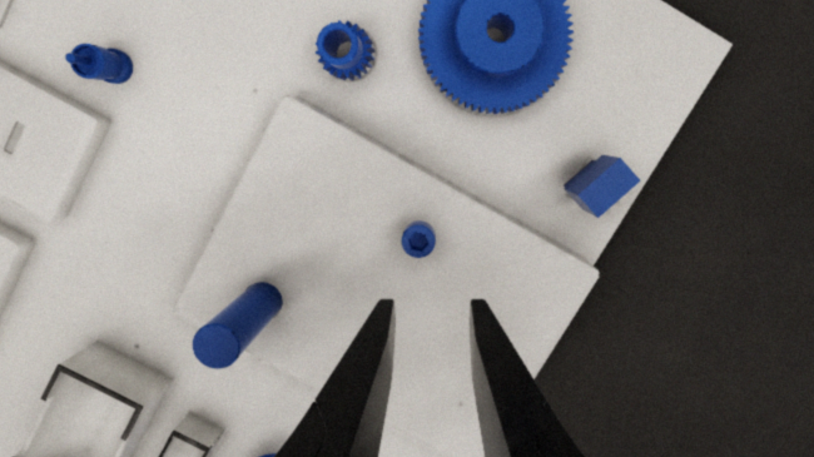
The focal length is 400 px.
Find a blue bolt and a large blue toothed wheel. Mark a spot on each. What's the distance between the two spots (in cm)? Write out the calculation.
Blue bolt: at (416, 234), depth ≈ 15.7 cm
Large blue toothed wheel: at (541, 55), depth ≈ 16.3 cm
Offset in the image plane ≈ 8.8 cm
Depth offset = 16.3 - 15.7 = 0.6 cm
Total distance = √(offset in the image plane² + depth offset²) = √(8.8² + 0.6²) = 8.8 cm
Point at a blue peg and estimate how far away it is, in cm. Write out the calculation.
Pixel: (253, 309)
Edges: (200, 362), (275, 287)
Apparent span = √((275 - 200)² + (362 - 287)²) = 106 px
True span ≈ 3.9 cm
Distance = focal length · true span / apparent span = 400 · 3.9 / 106 = 14.7 cm
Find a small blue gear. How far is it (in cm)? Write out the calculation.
Pixel: (358, 43)
Edges: (320, 30), (365, 66)
Apparent span = √((365 - 320)² + (66 - 30)²) = 58 px
True span ≈ 2.4 cm
Distance = focal length · true span / apparent span = 400 · 2.4 / 58 = 16.6 cm
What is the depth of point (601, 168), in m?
0.16
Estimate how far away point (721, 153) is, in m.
0.19
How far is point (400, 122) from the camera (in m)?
0.18
